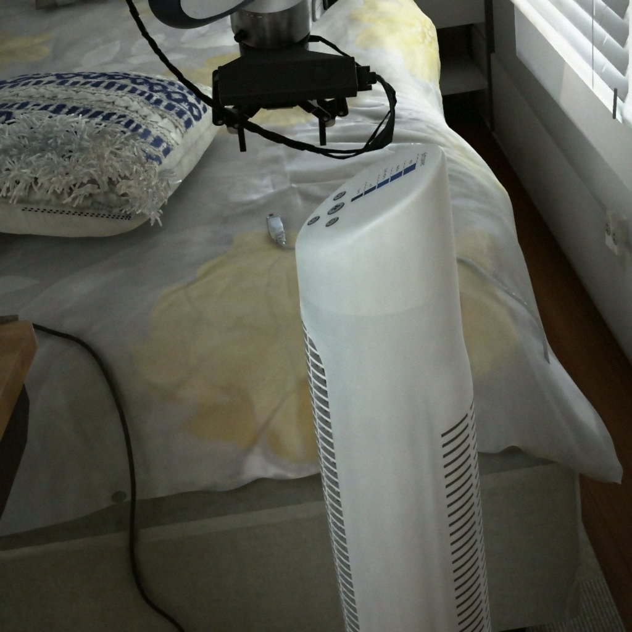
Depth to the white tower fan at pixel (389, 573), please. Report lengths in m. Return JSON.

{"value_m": 1.01}

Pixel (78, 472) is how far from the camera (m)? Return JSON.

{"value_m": 1.41}

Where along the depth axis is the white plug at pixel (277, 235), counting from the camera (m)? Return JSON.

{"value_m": 1.48}

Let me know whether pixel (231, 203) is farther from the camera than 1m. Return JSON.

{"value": true}

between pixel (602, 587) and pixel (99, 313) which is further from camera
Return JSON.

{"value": "pixel (602, 587)"}

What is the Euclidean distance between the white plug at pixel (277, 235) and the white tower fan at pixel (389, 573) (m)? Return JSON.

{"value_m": 0.58}

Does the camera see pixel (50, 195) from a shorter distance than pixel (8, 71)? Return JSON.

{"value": true}

